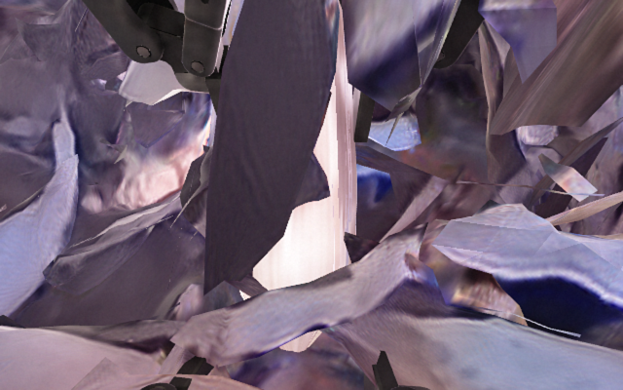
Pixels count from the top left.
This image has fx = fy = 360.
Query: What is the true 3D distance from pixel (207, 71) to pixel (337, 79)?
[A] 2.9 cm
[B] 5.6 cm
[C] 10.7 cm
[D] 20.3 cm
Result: B
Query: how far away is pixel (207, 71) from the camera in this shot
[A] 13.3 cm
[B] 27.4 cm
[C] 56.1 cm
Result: A
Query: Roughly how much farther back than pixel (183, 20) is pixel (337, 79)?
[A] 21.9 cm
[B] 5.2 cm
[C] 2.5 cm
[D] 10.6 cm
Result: C
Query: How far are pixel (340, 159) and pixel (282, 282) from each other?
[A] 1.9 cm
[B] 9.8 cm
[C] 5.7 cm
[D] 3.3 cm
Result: C
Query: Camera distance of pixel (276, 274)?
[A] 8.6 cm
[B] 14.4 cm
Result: B
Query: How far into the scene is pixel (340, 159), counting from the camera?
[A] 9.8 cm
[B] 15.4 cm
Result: B
